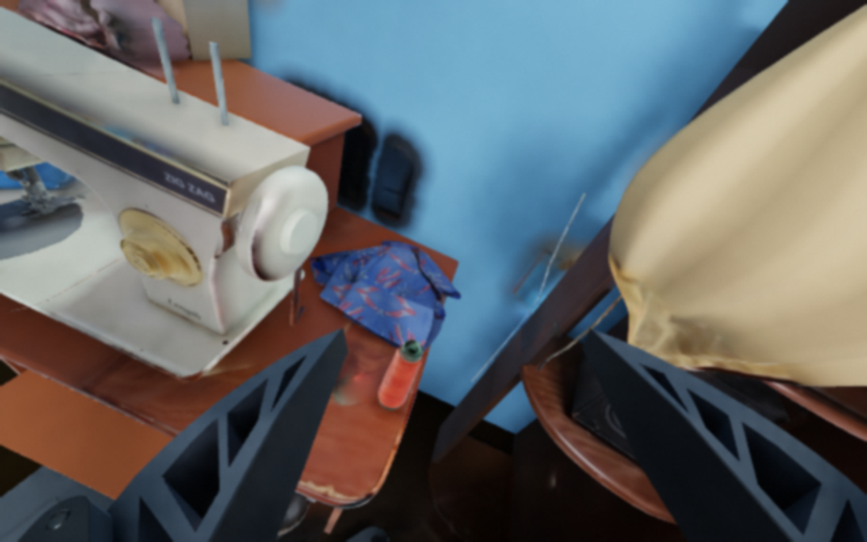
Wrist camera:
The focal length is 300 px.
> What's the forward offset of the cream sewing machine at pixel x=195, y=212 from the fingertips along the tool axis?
13.0 centimeters
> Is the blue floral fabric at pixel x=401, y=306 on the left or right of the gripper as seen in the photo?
Left
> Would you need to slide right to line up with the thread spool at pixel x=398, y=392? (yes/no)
No
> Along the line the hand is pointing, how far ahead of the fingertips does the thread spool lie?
13.8 centimeters
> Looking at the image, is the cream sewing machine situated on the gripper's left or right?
Left
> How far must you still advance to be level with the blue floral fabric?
30.2 centimeters
